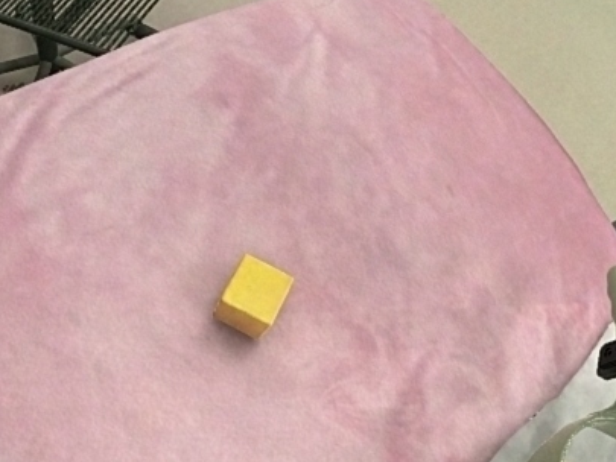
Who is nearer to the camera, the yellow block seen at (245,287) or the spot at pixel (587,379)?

the yellow block seen at (245,287)

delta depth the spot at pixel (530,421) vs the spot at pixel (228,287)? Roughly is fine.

2 inches

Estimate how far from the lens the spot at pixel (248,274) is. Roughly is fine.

11 inches

